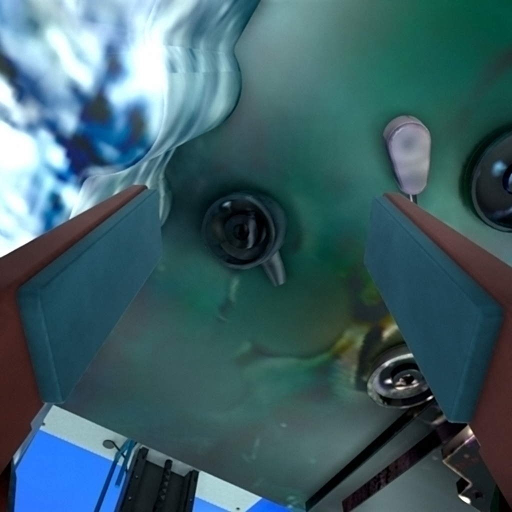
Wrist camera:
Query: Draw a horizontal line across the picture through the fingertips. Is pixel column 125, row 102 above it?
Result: Yep.
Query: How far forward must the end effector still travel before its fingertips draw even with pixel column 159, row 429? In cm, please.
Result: 14.2 cm.
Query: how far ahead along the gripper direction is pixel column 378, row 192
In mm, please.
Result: 123 mm.
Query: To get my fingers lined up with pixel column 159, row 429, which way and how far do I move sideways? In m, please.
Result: 0.091 m to the left.
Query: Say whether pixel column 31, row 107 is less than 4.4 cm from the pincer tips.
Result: Nope.
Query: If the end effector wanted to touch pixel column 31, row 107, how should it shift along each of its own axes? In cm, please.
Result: 7.5 cm to the left, 3.0 cm up and 2.3 cm forward.
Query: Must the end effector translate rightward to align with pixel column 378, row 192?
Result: Yep.
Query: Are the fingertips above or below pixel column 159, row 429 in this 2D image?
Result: Above.
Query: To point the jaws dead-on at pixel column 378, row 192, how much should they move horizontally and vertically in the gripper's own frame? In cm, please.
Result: 6.5 cm to the right and 2.1 cm down.
